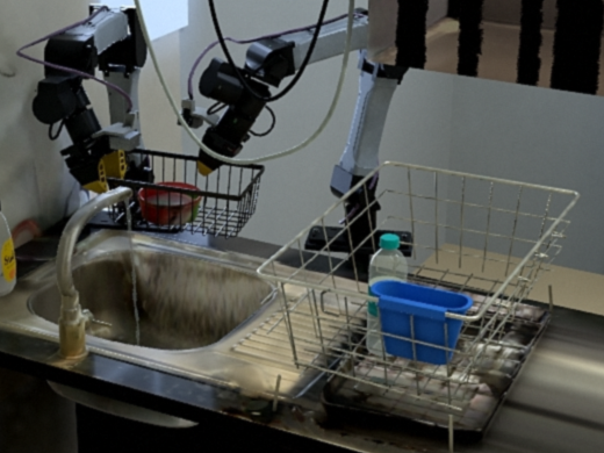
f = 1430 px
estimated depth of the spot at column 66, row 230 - 2.30 m
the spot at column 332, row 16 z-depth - 3.85 m
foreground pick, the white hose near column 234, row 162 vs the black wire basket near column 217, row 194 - The white hose
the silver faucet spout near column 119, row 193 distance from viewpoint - 2.38 m
